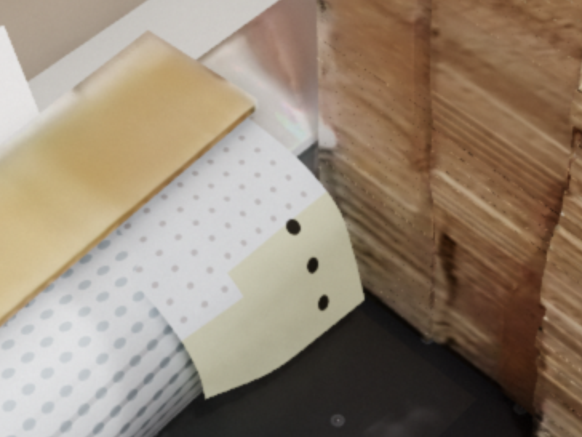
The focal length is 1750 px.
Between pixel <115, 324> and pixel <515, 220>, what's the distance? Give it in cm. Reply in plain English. That's roughly 22.9 centimeters.
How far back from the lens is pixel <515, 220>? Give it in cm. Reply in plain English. Estimated at 92.9 centimeters.
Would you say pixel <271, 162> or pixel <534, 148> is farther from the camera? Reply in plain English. Pixel <271, 162> is more distant.
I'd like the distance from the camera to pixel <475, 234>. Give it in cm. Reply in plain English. Around 97.5 centimeters.
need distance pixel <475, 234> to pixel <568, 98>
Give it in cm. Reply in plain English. Around 16.4 centimeters, point to point.
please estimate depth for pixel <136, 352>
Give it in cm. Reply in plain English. It's roughly 97.6 centimeters from the lens.
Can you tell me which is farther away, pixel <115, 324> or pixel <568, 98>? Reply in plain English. Pixel <115, 324> is the more distant one.
